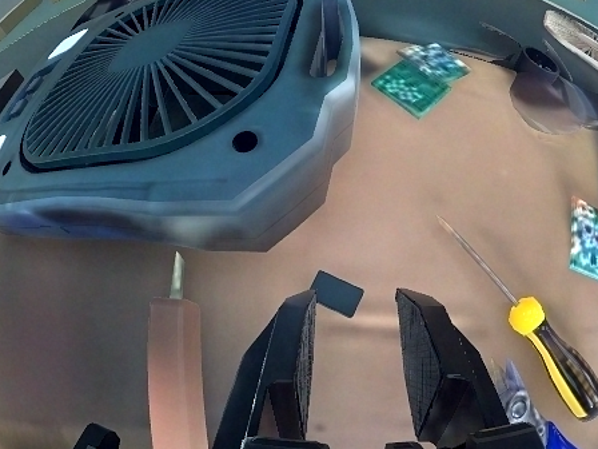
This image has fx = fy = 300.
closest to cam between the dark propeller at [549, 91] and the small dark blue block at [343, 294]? small dark blue block
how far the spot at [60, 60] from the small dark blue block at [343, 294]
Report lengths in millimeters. 258
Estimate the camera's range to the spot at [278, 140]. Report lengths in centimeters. 9.1
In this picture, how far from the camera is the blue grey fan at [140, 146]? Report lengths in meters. 0.095
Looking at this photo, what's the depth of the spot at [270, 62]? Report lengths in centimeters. 10.7
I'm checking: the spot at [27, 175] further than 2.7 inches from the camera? yes
